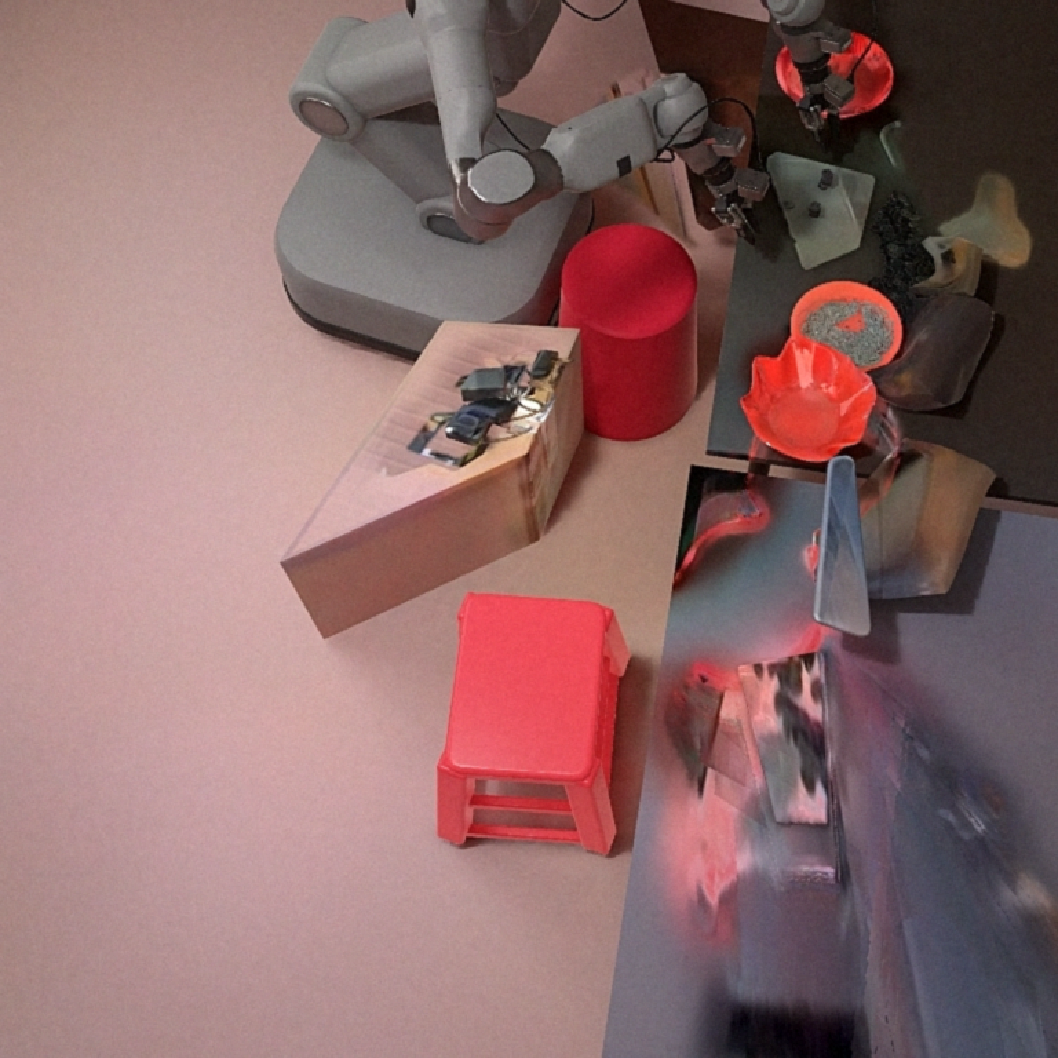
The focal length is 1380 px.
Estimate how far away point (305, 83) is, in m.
2.593
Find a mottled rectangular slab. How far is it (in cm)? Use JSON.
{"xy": [801, 802], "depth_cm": 211.5}
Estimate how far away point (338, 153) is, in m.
2.963
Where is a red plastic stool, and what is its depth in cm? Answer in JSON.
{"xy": [561, 696], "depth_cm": 236.3}
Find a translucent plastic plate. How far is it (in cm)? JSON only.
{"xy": [834, 233], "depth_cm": 253.4}
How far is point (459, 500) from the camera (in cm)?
257.7
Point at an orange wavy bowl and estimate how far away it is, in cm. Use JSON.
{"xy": [787, 398], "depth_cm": 239.0}
